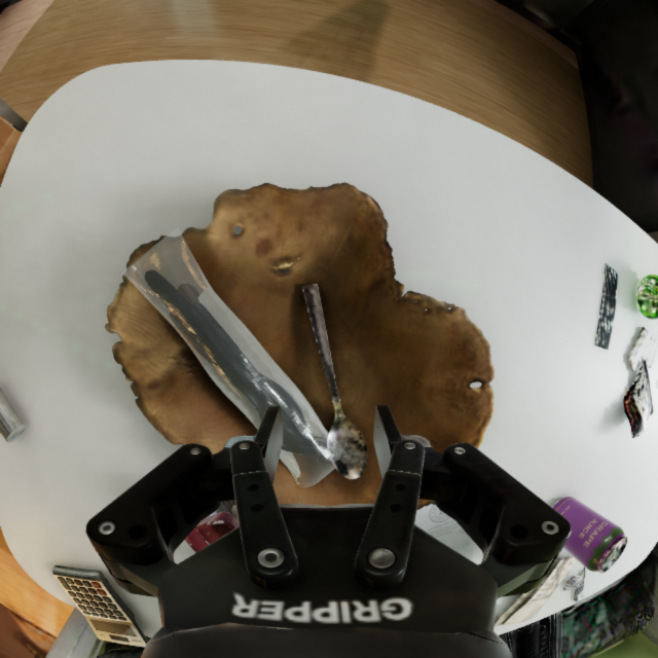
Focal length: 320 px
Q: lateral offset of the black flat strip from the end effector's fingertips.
0.361 m to the right
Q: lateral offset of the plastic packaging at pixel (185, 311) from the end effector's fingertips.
0.090 m to the left
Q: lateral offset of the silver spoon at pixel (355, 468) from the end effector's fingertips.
0.023 m to the right
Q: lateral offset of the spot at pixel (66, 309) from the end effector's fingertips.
0.253 m to the left
